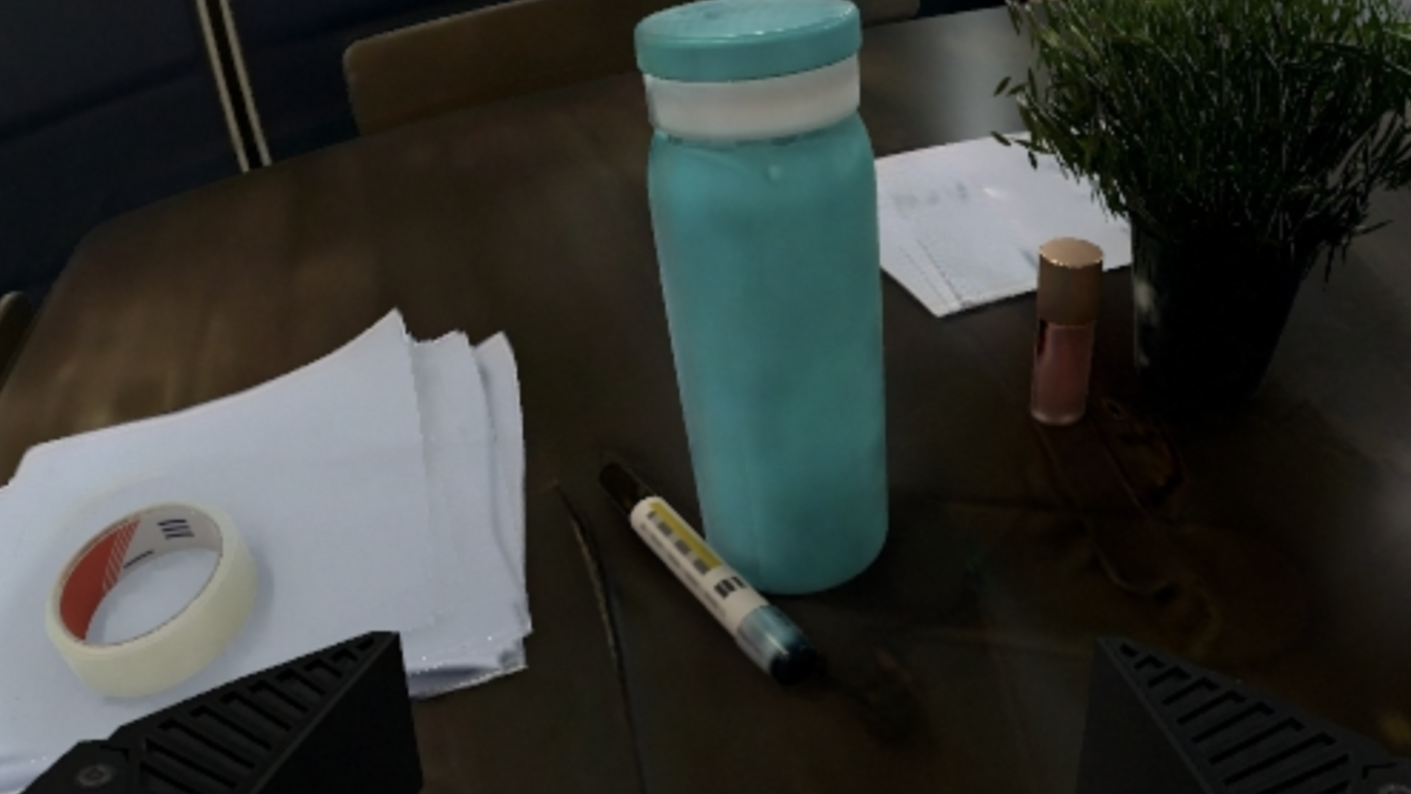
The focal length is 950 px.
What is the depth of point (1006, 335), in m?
0.47
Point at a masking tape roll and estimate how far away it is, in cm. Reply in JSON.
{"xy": [92, 578], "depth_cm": 32.3}
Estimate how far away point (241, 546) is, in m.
0.33
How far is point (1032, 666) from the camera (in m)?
0.29
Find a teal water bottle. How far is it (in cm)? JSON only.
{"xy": [806, 267], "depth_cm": 26.4}
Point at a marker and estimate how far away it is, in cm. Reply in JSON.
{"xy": [684, 546], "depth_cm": 33.5}
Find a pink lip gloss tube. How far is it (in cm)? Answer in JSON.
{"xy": [1061, 381], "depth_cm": 39.2}
